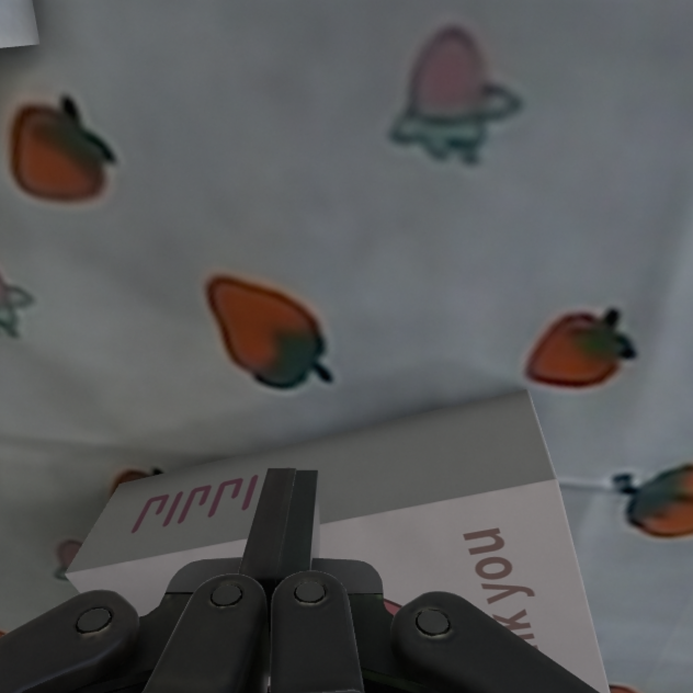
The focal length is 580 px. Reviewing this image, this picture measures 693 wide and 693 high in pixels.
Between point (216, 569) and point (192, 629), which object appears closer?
point (192, 629)

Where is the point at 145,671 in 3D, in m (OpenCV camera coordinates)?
(-0.029, 0.046, 0.082)

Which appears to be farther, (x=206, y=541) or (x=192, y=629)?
(x=206, y=541)

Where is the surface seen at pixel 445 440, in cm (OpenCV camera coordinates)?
(3.2, 3.1, 18.9)

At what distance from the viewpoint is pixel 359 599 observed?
0.096m

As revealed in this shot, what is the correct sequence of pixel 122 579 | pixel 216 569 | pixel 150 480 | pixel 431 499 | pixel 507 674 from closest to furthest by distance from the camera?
pixel 507 674
pixel 216 569
pixel 431 499
pixel 122 579
pixel 150 480

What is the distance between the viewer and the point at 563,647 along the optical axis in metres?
0.195

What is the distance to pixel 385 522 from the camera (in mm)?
173

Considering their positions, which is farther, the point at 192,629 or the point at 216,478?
the point at 216,478

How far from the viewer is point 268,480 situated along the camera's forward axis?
125mm

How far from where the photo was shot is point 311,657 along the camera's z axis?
7.7 centimetres

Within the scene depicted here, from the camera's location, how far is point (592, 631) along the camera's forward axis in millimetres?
189

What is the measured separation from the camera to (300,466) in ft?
0.670

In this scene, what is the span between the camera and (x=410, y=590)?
187 millimetres

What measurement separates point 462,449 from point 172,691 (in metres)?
0.125

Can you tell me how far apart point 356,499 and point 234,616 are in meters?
0.097

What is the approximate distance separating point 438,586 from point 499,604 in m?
0.021

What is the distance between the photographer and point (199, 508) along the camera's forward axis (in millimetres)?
204

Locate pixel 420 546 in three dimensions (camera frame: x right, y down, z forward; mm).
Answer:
(23, 61, 177)

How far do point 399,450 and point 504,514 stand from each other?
1.60 inches

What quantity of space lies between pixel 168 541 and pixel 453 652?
0.140 meters

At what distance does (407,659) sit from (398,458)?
0.110 meters

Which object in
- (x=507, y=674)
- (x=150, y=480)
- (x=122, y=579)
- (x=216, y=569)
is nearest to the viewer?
(x=507, y=674)
